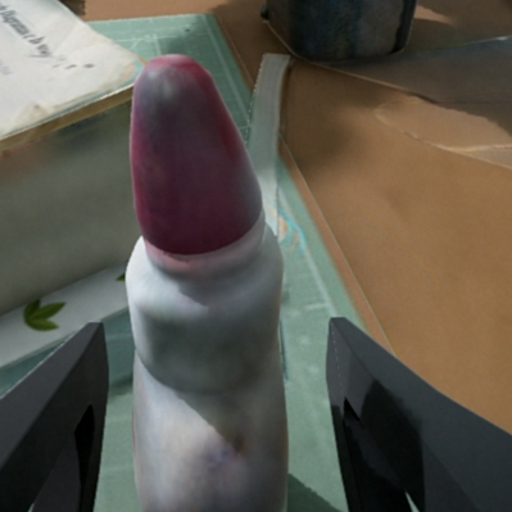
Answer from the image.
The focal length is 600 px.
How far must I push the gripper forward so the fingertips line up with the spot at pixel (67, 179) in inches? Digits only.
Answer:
2.3
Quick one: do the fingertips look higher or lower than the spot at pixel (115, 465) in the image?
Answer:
higher
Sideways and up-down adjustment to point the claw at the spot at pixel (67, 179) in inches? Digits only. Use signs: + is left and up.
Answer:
[+1.6, +0.3]
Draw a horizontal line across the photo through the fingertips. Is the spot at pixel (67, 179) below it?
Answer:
no
